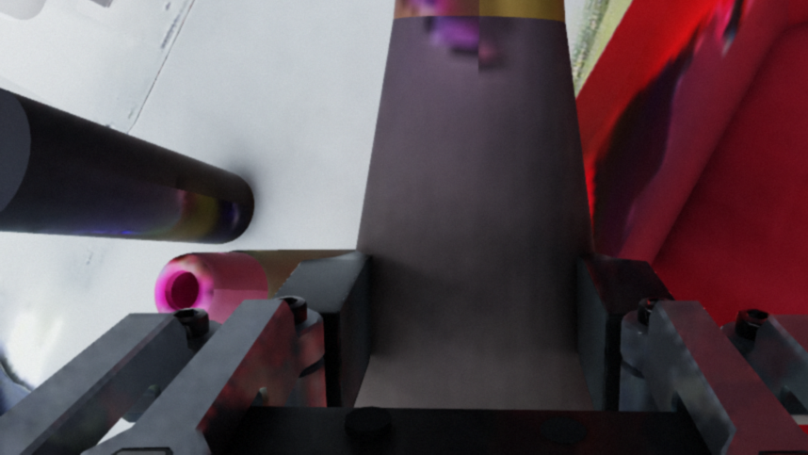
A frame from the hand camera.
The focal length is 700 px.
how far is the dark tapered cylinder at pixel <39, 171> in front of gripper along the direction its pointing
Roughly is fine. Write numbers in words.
Twelve centimetres

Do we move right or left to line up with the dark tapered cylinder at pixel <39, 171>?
Left

